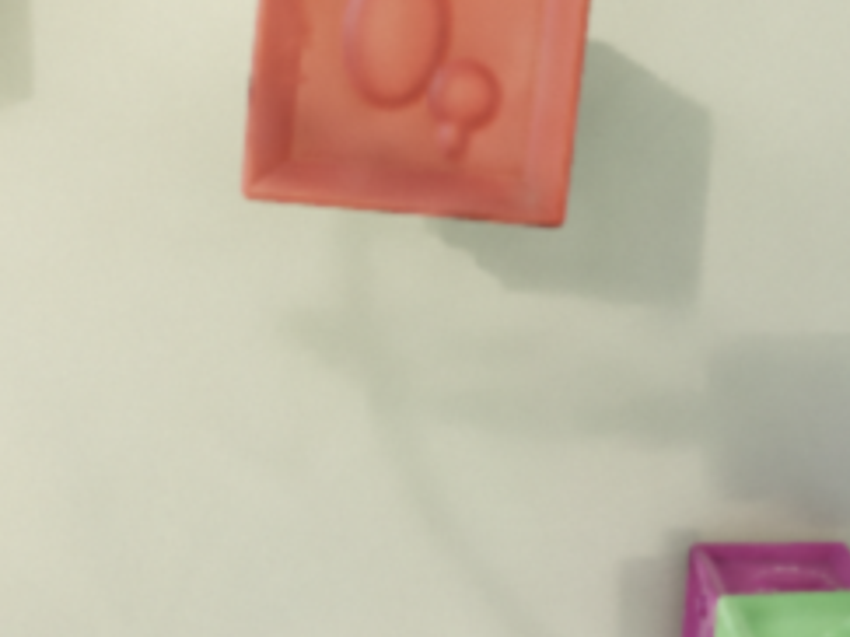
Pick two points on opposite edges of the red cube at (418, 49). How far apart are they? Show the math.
Real size ≈ 5.3 cm
Opposite edges: (255, 35), (583, 65)
Size in the image = √((583 − 255)² + (65 − 35)²) = 329 px
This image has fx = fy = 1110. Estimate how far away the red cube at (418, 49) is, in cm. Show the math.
Depth = focal length × real size / size in the image = 1110 × 5.3 / 329 = 17.9 cm
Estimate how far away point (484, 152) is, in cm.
17.9
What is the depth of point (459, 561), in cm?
36.0
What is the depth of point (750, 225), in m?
0.344
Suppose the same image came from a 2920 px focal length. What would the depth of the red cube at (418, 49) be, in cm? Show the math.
Depth = focal length × real size / size in the image = 2920 × 5.3 / 329 = 47.0 cm
